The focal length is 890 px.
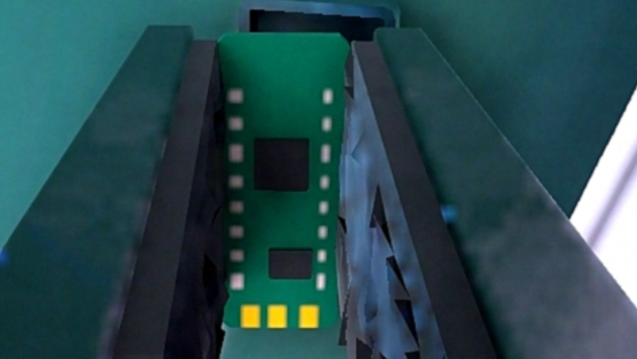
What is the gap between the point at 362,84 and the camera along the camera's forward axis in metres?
0.064

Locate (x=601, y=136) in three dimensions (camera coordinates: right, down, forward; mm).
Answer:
(28, -4, 89)

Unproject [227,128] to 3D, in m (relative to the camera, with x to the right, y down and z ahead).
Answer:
(-0.008, -0.004, 0.075)

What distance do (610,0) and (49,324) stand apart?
66mm

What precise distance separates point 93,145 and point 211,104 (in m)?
0.013

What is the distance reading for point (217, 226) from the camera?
0.204 ft

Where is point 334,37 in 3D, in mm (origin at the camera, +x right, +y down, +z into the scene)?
(1, -12, 72)

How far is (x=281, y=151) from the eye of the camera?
0.076 m

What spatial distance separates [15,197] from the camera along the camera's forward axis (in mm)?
106

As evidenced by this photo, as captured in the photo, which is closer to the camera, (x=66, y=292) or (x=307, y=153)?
(x=66, y=292)

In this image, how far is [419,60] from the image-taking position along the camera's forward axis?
0.066m

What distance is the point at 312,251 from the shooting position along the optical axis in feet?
0.265

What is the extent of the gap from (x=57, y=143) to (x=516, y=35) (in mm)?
52

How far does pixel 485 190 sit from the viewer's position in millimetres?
47

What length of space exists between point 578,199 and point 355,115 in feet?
0.121

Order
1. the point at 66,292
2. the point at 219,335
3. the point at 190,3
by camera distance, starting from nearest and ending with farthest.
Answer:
1. the point at 66,292
2. the point at 219,335
3. the point at 190,3

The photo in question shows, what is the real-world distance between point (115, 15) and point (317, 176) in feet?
0.104

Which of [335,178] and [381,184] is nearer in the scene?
[381,184]

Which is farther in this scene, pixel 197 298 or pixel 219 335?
pixel 219 335

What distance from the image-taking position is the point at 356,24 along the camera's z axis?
0.285 feet

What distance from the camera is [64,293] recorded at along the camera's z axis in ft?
0.121

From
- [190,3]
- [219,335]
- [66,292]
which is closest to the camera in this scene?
[66,292]
